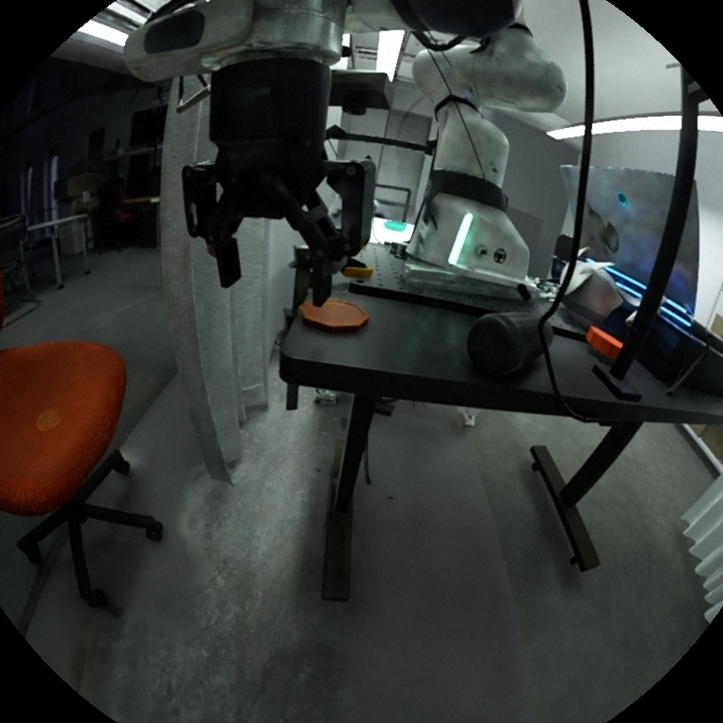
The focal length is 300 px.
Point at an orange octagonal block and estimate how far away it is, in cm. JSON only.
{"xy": [329, 320], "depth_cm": 26.1}
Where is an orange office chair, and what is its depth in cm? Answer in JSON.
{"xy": [81, 392], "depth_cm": 42.2}
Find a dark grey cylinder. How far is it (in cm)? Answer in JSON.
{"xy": [505, 345], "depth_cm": 21.1}
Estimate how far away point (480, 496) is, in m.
1.051
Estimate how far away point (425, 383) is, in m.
0.225
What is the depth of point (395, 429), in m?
1.328
